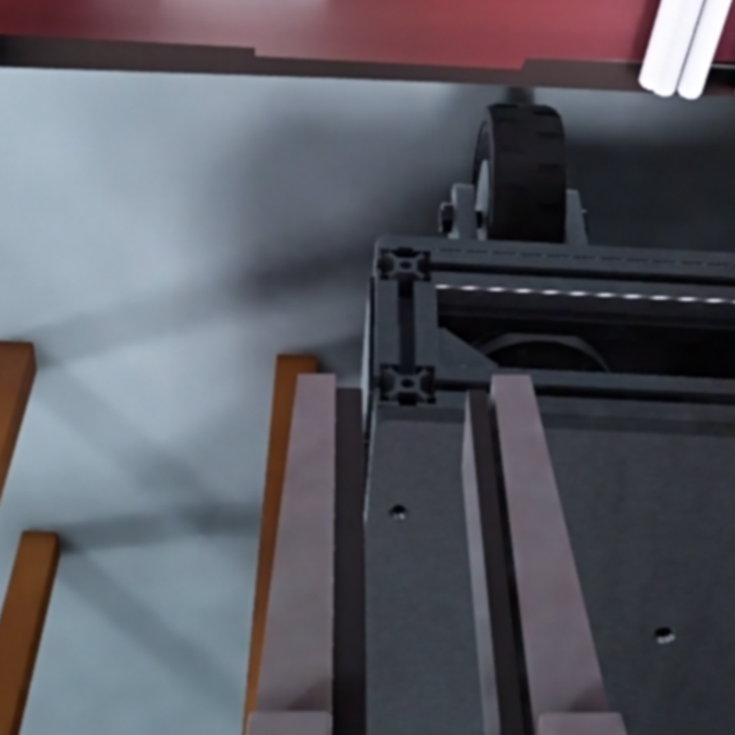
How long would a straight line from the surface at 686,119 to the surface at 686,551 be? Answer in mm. Just about 375 mm.
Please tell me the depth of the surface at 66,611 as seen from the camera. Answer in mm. Approximately 1319 mm.
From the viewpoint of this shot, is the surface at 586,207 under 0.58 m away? No
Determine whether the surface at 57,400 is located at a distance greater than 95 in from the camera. No
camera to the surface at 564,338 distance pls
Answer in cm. It's about 76.8 cm away.
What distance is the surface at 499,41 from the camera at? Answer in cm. Around 20.4 cm.
